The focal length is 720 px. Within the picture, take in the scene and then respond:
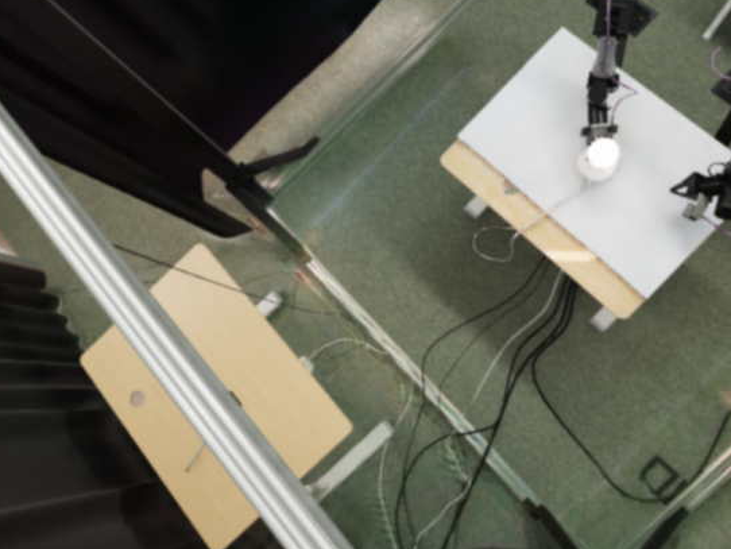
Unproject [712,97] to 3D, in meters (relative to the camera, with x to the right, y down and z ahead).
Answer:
(1.366, -0.695, 2.845)

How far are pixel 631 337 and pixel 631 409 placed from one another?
0.884 ft

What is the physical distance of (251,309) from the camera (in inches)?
91.52

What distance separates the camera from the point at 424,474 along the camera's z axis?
2868mm

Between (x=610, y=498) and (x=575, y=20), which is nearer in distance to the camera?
(x=610, y=498)

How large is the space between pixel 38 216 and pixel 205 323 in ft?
4.804

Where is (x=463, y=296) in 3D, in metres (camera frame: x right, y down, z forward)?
(0.401, 0.089, 2.953)

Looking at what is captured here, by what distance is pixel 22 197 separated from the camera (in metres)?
0.927

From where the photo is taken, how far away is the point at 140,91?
2160 mm

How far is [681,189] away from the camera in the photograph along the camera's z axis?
2.216m

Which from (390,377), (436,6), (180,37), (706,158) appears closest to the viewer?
(706,158)

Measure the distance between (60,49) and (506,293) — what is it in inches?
72.81

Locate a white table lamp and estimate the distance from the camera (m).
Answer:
[604,151], 2.097 m

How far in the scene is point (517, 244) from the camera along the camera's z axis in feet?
9.627

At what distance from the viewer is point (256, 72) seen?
9.948ft

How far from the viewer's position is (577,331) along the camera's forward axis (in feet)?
9.244

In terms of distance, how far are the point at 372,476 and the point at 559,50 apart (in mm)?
1760

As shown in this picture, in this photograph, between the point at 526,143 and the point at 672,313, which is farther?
the point at 672,313
